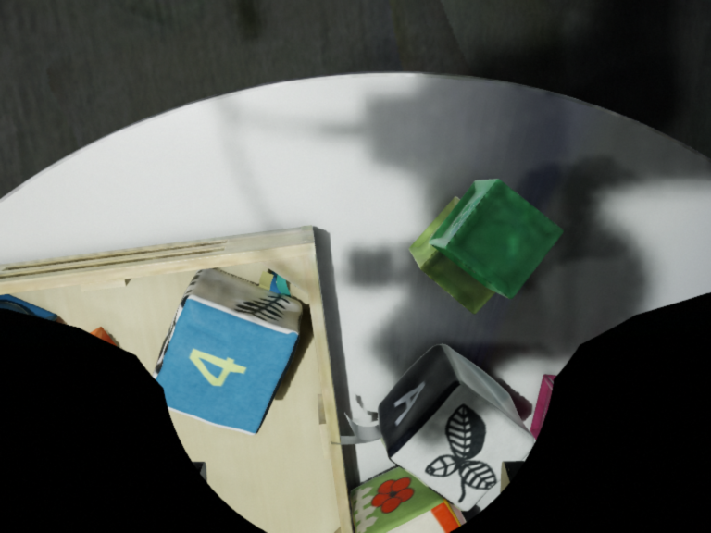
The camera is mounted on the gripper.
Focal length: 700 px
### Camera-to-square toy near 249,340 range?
Looks like 0.456 m.

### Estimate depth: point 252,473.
Around 0.574 m.

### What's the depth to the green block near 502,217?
It's about 0.432 m away.

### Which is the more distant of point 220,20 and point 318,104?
It would be point 220,20.

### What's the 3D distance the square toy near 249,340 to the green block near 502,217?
Roughly 0.179 m in a straight line.

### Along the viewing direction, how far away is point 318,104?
About 0.500 m.

